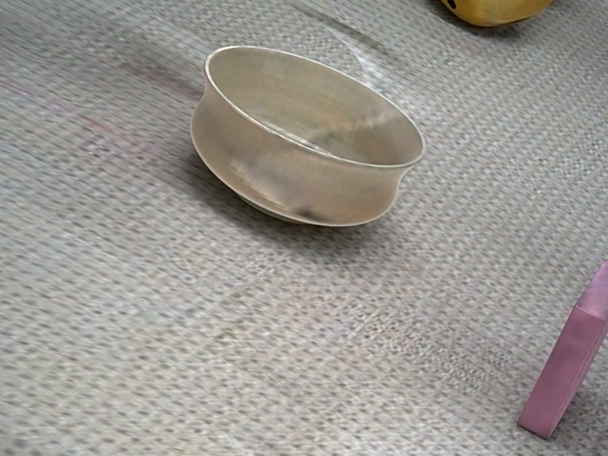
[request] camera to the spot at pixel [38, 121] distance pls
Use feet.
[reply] 4.2
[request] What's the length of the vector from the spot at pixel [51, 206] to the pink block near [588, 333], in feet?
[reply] 0.8
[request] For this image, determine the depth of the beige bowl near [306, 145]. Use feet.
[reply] 4.5
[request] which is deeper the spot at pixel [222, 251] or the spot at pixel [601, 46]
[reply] spot at pixel [601, 46]
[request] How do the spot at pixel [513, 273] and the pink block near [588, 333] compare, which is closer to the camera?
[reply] pink block near [588, 333]
